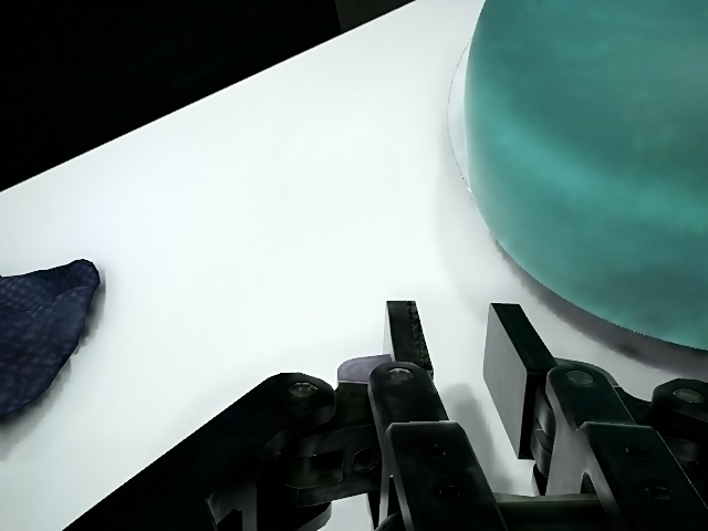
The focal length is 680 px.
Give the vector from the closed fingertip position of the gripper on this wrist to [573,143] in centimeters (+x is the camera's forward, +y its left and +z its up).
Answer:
(-1.5, -2.7, 4.7)

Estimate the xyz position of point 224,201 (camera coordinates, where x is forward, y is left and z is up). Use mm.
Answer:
(284, 54, 26)

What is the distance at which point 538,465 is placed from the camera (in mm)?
136

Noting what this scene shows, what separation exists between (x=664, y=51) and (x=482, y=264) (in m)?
0.095

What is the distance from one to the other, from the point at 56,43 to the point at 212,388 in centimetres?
44.6

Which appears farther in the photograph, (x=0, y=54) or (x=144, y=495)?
(x=0, y=54)

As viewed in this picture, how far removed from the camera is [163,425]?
0.754ft

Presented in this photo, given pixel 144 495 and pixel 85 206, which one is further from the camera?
pixel 85 206

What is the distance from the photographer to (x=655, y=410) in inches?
4.91

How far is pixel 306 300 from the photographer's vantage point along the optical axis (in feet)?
0.791

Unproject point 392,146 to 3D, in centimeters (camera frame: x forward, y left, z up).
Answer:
(27.2, -1.5, 4.7)

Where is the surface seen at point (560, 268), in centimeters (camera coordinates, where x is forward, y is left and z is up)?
(18.3, -5.5, -0.1)

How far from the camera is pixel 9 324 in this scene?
9.38 inches

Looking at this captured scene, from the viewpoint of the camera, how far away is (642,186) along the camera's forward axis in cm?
15.1

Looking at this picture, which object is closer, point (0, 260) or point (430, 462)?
point (430, 462)

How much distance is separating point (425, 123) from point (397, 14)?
7.7 cm

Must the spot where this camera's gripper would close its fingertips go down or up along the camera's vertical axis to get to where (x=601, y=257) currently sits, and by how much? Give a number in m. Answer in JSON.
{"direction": "up", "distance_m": 0.020}

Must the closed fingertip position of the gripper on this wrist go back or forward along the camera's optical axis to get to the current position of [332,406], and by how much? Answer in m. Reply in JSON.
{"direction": "back", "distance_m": 0.054}

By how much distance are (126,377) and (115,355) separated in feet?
0.041

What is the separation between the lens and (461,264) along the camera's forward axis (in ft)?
0.752

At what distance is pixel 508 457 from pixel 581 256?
2.34 inches

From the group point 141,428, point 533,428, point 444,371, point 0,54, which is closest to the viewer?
point 533,428

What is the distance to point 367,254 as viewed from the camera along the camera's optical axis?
0.244 metres

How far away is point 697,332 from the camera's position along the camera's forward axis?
0.545ft

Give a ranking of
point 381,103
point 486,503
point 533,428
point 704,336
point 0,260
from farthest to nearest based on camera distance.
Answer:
1. point 0,260
2. point 381,103
3. point 704,336
4. point 533,428
5. point 486,503

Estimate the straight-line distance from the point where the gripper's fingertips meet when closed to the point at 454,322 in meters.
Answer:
0.043

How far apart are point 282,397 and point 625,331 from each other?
0.121m
